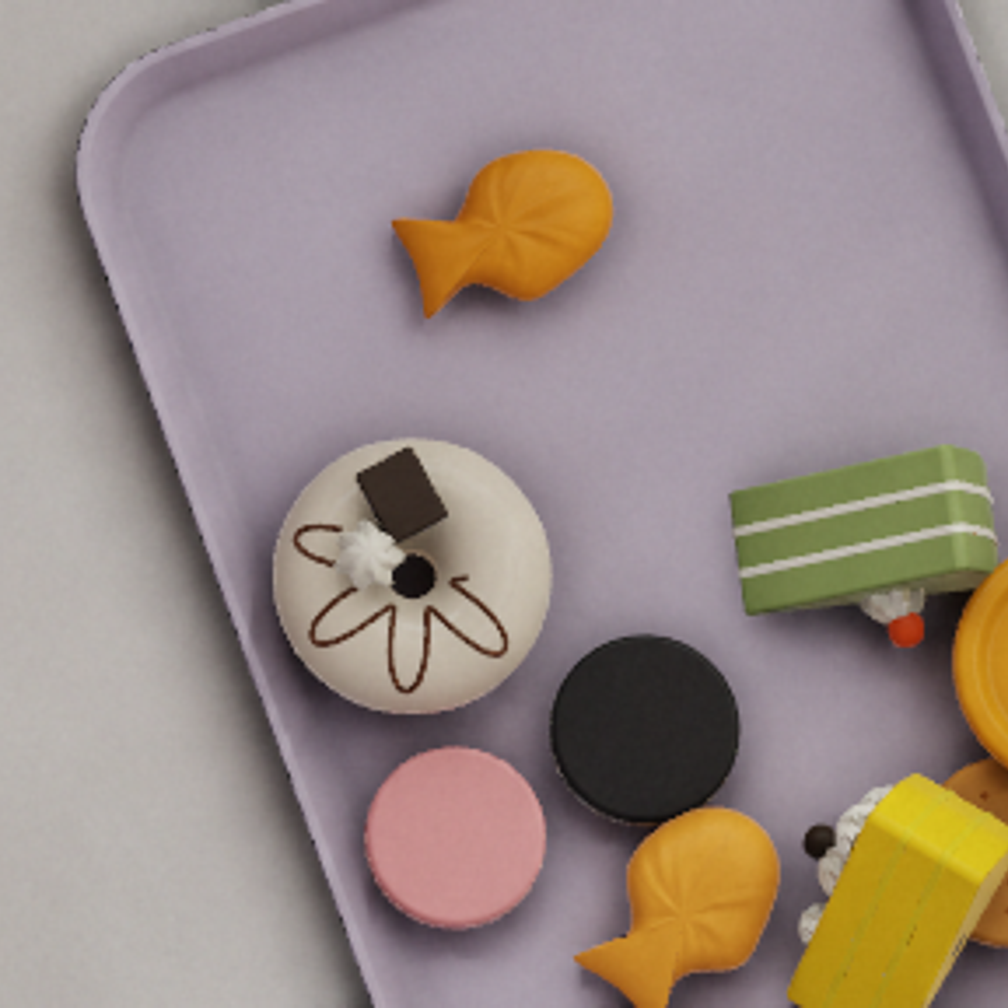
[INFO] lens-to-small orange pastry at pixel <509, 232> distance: 1.70 m
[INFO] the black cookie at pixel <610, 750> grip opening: 0.05 m
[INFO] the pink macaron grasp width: 0.04 m
